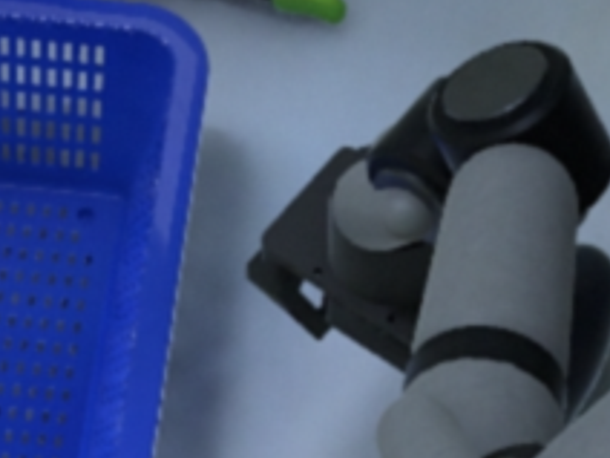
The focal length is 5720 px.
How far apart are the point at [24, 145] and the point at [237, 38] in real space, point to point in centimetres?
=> 13 cm
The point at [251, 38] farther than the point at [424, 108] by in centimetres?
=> 40 cm
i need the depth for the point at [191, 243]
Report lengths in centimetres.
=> 273 cm
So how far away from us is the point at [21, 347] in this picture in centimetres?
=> 270 cm
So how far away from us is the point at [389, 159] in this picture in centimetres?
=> 239 cm
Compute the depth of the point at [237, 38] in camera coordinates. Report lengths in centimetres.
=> 279 cm
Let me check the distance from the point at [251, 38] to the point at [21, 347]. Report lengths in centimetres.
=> 21 cm
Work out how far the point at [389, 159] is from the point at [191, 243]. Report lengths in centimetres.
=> 36 cm
